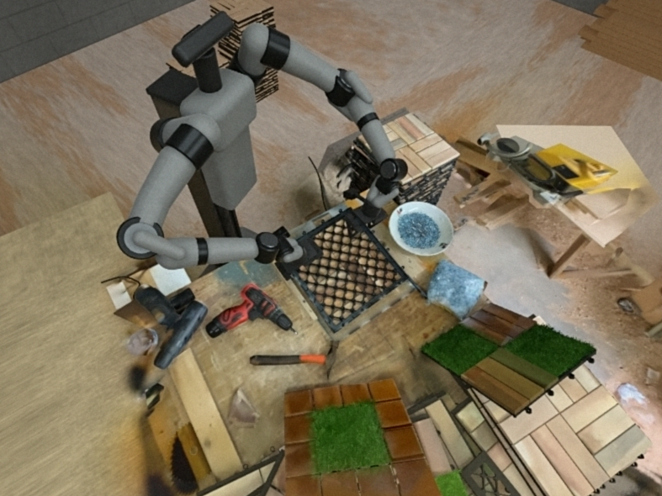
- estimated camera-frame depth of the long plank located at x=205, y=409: 91.4 cm
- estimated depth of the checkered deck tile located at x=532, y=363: 90.1 cm
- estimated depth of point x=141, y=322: 100.7 cm
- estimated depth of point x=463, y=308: 111.7 cm
